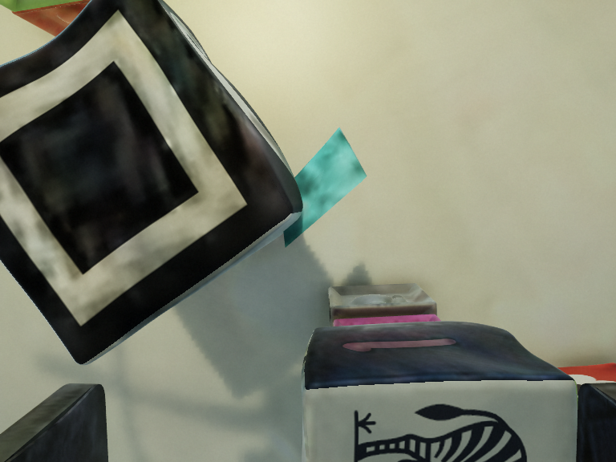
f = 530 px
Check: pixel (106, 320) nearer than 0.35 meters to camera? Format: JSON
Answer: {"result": true}
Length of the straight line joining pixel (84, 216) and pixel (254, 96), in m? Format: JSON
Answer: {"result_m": 0.203}
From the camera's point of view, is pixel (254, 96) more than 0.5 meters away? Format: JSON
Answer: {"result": false}
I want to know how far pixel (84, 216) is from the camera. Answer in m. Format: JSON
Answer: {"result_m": 0.139}
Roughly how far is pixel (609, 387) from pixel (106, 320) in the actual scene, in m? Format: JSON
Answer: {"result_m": 0.117}
